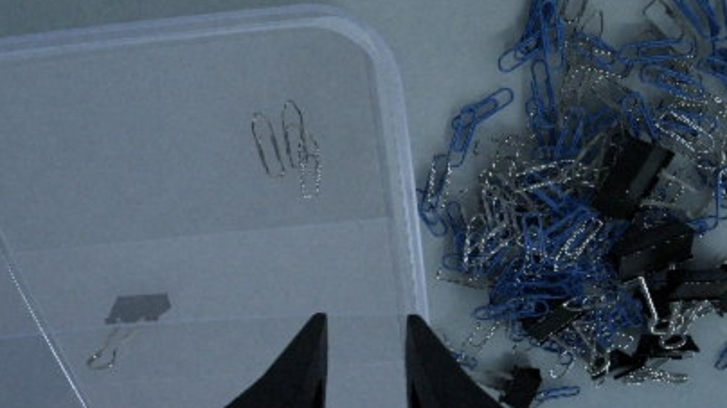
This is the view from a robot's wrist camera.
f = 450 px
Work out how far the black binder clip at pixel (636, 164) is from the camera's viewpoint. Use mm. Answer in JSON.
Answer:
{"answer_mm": 171}
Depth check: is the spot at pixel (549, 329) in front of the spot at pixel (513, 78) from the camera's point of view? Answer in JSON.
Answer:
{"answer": false}
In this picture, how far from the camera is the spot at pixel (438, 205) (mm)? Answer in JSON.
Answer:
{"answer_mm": 207}
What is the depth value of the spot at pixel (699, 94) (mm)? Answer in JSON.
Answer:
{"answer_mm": 181}
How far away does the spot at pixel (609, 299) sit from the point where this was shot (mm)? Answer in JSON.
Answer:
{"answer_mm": 213}
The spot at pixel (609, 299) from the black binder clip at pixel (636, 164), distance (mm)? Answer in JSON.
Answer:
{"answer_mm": 74}
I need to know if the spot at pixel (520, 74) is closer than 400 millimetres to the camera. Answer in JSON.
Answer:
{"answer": true}
